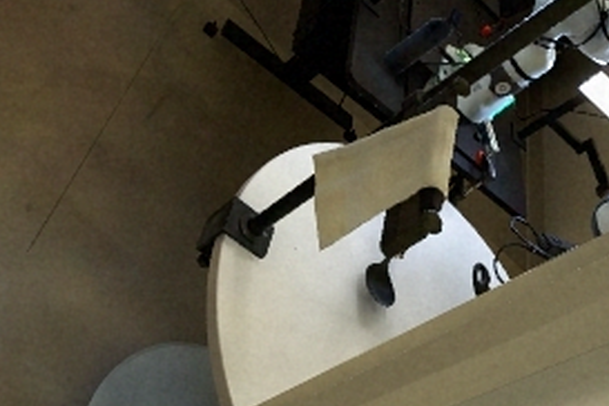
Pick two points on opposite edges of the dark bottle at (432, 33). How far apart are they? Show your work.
Real size: about 20.2 cm
Edges: (388, 67), (460, 13)
Size in the image = sqrt((460 - 388)^2 + (67 - 13)^2) = 90 px
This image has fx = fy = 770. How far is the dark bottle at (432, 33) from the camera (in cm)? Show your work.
Depth = focal length * real size / size in the image = 770 * 20.2 / 90 = 172.8 cm
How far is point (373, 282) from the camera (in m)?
1.402
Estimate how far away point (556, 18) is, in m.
0.899
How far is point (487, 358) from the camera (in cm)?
38.8
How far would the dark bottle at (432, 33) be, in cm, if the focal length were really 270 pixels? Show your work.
Depth = focal length * real size / size in the image = 270 * 20.2 / 90 = 60.6 cm
